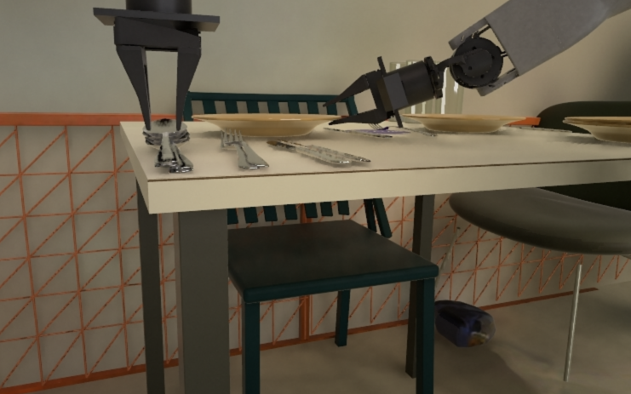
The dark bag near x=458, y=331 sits 1.538 meters from the camera.
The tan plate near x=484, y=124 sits 0.863 meters from the camera.
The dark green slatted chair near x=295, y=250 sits 1.182 meters from the camera.
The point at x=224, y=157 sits 0.468 meters from the camera.
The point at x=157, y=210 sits 0.351 meters from the camera.
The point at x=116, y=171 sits 1.315 meters from the camera.
